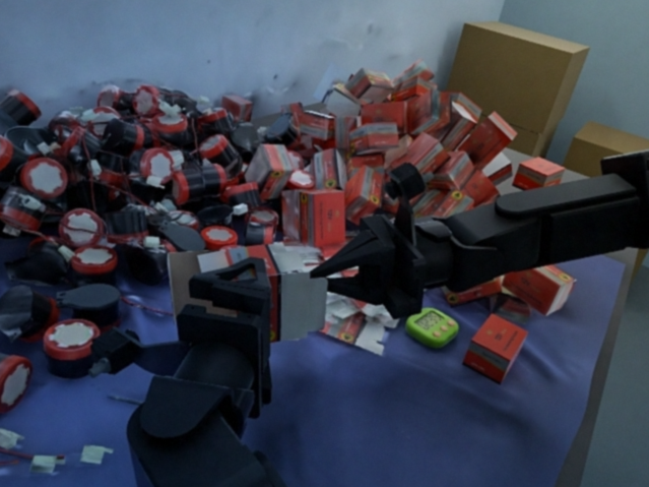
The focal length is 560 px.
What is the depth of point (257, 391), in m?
0.455
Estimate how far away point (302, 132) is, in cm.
106.3
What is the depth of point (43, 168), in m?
0.704
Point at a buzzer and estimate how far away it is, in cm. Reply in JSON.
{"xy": [185, 242], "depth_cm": 75.8}
